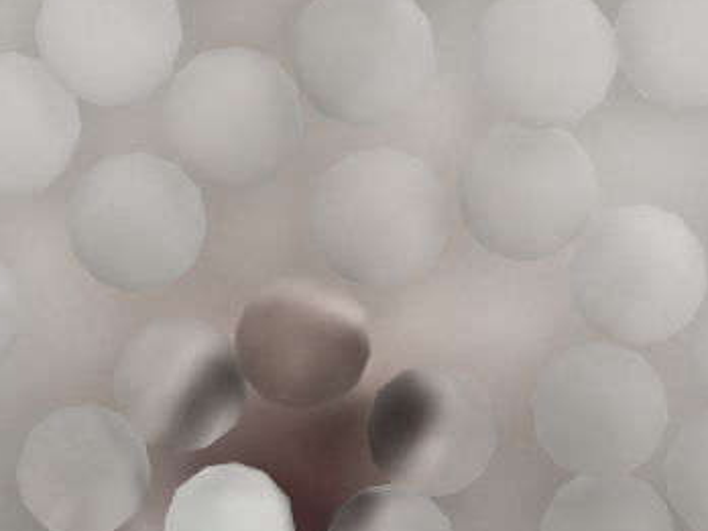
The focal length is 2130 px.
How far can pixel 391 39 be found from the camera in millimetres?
179

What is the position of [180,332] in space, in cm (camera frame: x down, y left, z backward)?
(0.6, 1.6, -19.1)

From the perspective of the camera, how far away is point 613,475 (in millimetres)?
197

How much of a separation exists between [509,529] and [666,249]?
0.038m

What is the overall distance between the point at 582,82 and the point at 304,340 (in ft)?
0.109

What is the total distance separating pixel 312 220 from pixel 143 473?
29 mm

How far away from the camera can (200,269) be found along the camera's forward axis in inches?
7.88

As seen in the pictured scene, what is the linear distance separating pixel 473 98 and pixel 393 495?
0.038 meters

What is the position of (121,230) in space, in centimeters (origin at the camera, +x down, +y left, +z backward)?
(-0.3, 2.0, -18.5)

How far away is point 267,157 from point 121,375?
0.082 ft

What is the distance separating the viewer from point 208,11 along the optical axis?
192 mm

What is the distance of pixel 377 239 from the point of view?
18.6 centimetres

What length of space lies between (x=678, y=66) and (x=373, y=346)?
41 mm

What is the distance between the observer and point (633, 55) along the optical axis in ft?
0.605

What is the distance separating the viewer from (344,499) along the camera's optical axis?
20.9 cm

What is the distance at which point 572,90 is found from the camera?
7.13 inches

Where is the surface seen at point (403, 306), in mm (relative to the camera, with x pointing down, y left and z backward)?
(4, -5, -202)

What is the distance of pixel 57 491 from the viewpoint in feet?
0.634
